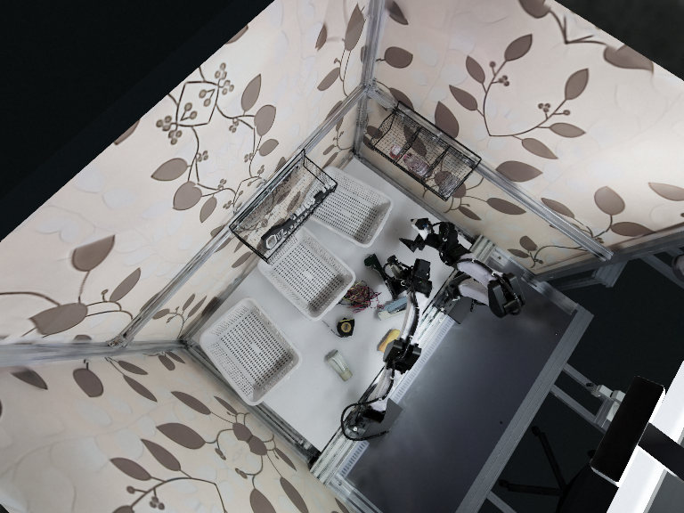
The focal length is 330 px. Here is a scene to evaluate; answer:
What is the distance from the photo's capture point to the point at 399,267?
4.174ft

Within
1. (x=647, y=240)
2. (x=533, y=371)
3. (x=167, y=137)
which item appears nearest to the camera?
(x=167, y=137)

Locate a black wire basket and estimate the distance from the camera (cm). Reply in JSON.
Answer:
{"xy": [334, 188], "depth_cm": 113.4}

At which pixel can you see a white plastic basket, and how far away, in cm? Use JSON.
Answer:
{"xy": [385, 210], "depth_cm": 147.5}

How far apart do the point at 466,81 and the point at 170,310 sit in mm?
1185

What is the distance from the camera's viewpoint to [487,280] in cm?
108.6

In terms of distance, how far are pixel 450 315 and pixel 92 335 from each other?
4.086 feet

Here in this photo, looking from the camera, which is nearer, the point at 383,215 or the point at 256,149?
the point at 256,149

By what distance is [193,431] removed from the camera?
922 mm

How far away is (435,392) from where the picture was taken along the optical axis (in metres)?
1.363

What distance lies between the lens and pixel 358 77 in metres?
1.167

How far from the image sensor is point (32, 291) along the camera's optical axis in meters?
0.624

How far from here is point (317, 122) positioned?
1135mm

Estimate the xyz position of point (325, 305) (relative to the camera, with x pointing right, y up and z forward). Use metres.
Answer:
(-0.068, -0.204, 1.369)

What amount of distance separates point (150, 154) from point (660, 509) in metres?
1.025

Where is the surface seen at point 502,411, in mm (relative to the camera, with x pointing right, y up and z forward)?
(658, -632, 1358)

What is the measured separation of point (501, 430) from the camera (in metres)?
1.340

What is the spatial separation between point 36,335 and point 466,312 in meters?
1.387

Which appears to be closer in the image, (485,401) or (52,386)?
(52,386)
